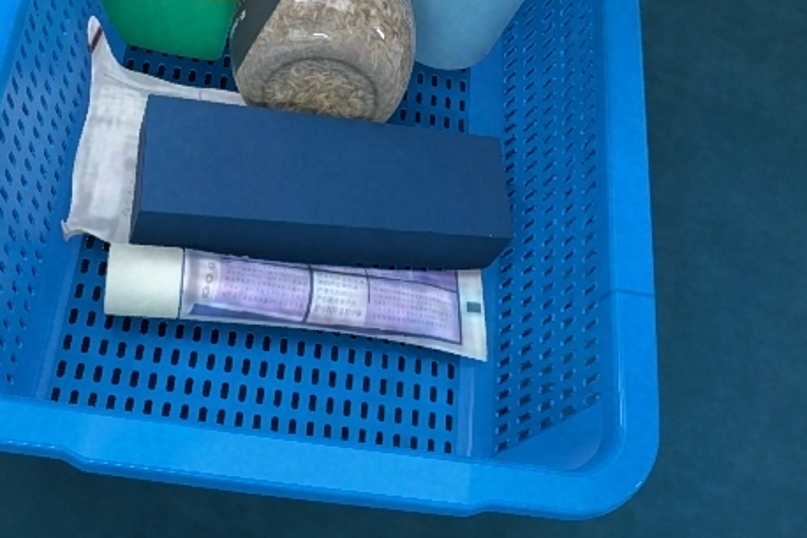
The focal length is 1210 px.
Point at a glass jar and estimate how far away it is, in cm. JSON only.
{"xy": [340, 32], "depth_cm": 50.9}
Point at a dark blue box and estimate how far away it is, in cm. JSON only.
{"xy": [245, 161], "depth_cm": 50.7}
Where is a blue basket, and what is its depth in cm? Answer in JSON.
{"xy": [587, 471], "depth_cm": 41.4}
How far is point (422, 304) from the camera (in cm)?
53.2
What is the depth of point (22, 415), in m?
0.38
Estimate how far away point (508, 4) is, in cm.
56.9
